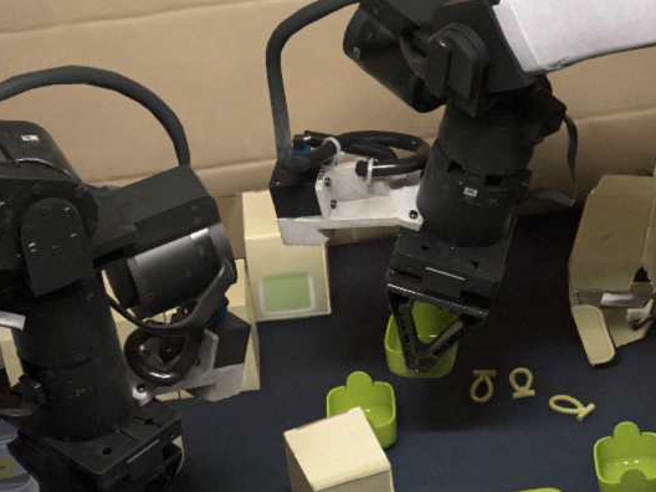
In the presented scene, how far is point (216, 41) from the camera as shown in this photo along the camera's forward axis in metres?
2.66

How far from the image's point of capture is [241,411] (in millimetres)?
2625

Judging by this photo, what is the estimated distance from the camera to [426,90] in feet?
7.97

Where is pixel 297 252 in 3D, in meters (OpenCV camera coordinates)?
(-0.019, 0.004, 2.666)

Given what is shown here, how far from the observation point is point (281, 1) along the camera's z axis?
2646 millimetres

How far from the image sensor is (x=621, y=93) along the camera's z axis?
106.02 inches

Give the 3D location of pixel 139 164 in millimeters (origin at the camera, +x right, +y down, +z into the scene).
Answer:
(-123, -53, 2714)

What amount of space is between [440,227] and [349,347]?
23.4 cm

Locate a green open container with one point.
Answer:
(640, 457)

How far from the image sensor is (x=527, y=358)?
2.63 metres

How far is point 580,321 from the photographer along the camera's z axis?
8.515ft

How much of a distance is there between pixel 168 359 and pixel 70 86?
1.191 feet

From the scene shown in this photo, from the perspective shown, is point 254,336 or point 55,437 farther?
point 254,336

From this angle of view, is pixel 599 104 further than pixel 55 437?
Yes

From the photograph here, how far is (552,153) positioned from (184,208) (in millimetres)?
481

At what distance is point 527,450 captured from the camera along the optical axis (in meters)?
2.56

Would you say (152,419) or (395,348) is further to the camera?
(395,348)
